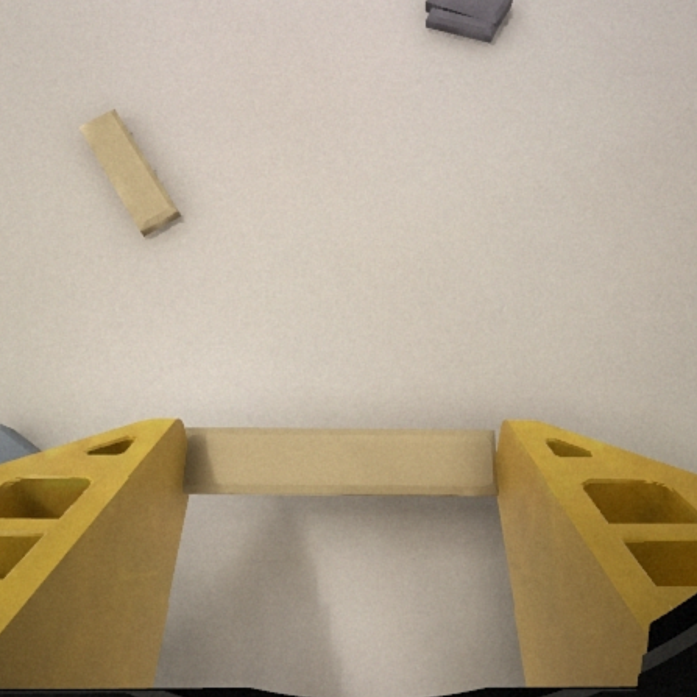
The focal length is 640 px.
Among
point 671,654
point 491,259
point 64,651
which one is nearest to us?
point 671,654

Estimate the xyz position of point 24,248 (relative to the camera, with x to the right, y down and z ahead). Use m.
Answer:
(-0.083, -0.026, 0.166)

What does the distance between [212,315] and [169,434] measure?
6.0 cm

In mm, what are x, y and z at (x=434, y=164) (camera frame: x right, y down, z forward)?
(22, -48, 164)

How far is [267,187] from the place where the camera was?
0.545 ft

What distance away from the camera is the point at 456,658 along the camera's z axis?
4.81 inches

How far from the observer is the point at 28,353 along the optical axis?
155mm

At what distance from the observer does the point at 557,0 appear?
0.596 ft

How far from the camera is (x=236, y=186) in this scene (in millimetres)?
167

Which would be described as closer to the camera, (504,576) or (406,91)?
(504,576)

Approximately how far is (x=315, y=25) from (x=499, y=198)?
0.08 meters

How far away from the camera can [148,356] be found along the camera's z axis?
15.1cm

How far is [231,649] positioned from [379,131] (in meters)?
0.13

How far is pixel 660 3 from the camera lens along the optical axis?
17.8 centimetres

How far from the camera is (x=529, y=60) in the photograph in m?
0.17

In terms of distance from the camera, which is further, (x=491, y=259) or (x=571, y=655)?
(x=491, y=259)

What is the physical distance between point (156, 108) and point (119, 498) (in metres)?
0.13
